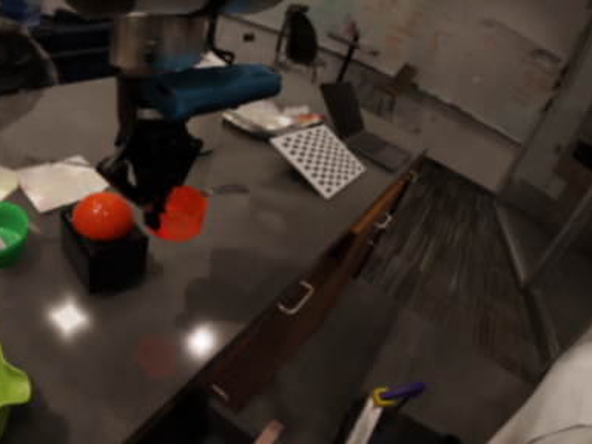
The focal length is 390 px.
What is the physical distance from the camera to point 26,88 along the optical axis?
908 mm

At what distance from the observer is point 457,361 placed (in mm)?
1927

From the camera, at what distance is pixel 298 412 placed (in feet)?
4.621

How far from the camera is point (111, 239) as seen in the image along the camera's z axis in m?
0.465

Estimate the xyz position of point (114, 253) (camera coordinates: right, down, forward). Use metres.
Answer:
(-0.240, 0.041, 0.472)

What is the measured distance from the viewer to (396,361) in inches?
70.93

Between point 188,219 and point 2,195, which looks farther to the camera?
point 2,195

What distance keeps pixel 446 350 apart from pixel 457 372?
0.151 meters

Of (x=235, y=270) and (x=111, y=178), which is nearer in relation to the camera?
(x=111, y=178)

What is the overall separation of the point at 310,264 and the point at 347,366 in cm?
116.4

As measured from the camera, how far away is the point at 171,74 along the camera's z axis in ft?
0.851

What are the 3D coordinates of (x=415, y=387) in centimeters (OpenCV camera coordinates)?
(18.7, 25.8, 54.4)

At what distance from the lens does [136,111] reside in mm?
316

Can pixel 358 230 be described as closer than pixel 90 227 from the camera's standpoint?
No

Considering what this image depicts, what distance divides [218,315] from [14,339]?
28.8 centimetres

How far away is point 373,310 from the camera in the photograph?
206.6 cm

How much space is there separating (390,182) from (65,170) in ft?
2.947

